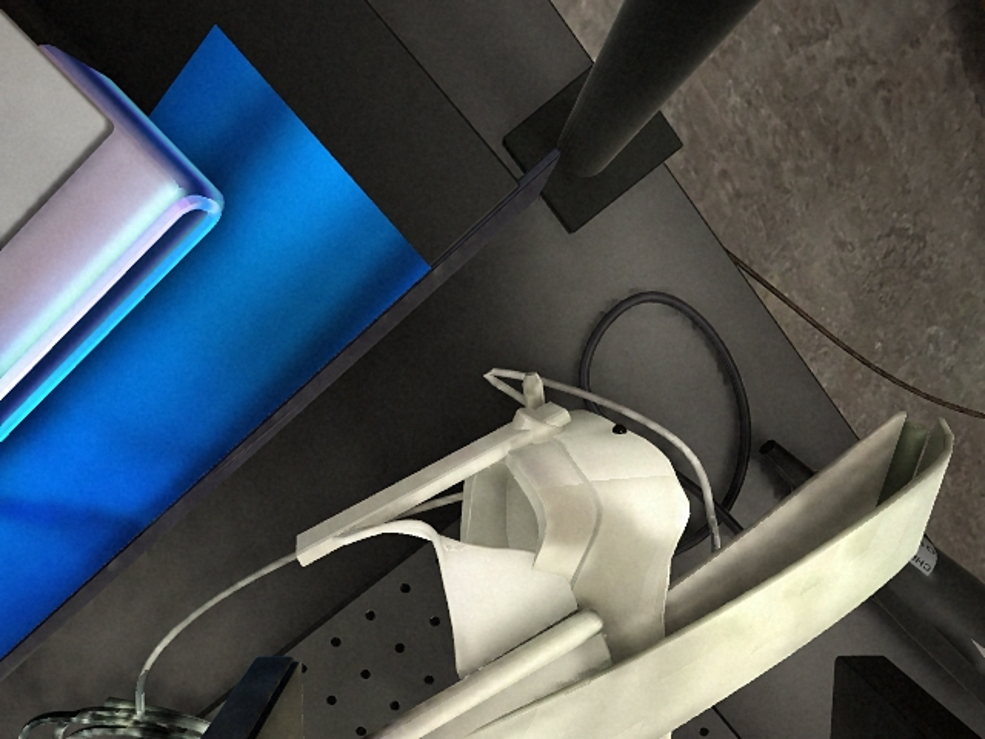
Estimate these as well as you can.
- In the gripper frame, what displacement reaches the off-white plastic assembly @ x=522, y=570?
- 2 mm left, 26 mm down, 96 mm forward
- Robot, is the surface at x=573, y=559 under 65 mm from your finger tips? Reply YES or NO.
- NO
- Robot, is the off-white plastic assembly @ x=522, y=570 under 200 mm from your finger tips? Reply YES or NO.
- YES
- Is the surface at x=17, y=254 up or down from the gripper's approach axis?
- up
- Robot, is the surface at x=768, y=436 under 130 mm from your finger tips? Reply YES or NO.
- NO
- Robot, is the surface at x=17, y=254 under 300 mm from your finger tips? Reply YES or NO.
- YES
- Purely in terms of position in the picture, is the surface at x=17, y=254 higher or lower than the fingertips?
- higher
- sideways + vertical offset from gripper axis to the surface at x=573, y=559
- 17 mm right, 21 mm down
